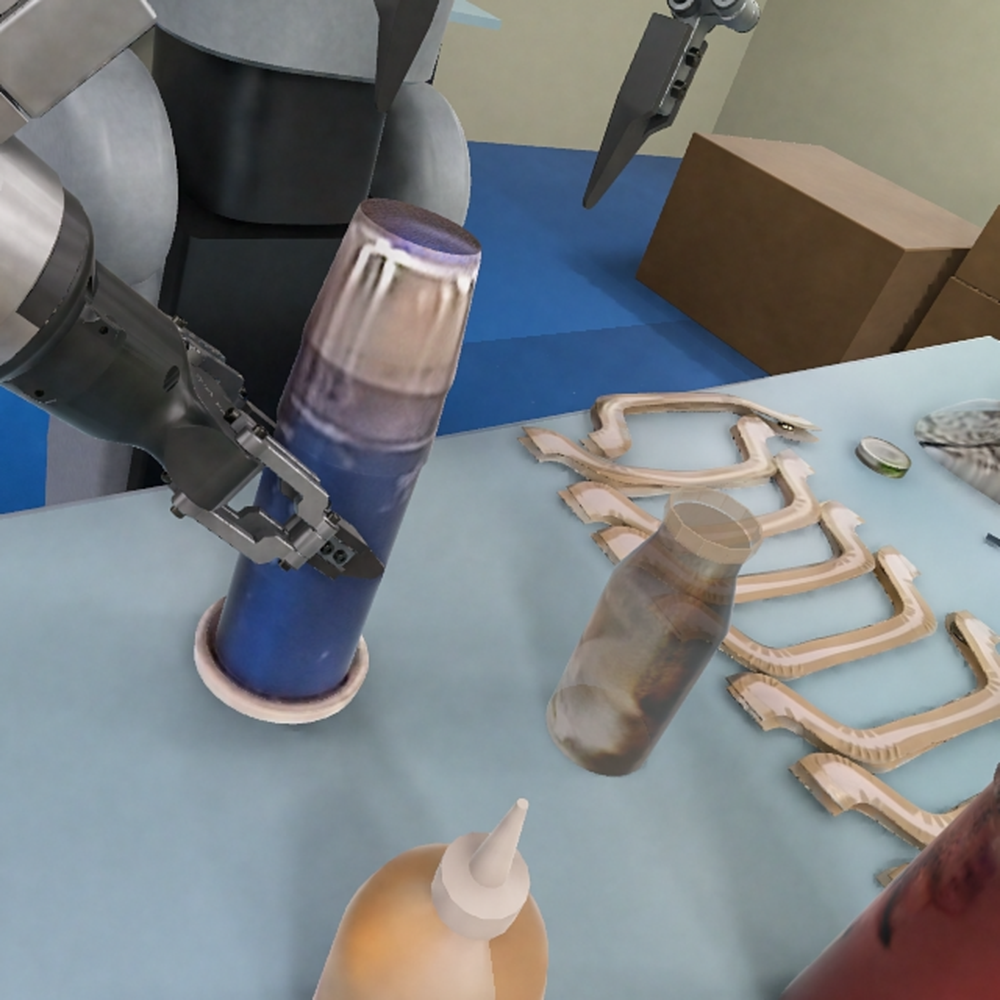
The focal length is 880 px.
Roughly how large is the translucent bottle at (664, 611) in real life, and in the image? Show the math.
True size ~ 16.6 cm
Endpoints: (586, 770), (724, 493)
Size in the image = sqrt((724 - 586)**2 + (770 - 493)**2) = 309 px
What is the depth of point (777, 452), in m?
0.839
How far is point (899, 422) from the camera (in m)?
0.981
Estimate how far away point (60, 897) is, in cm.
35.3
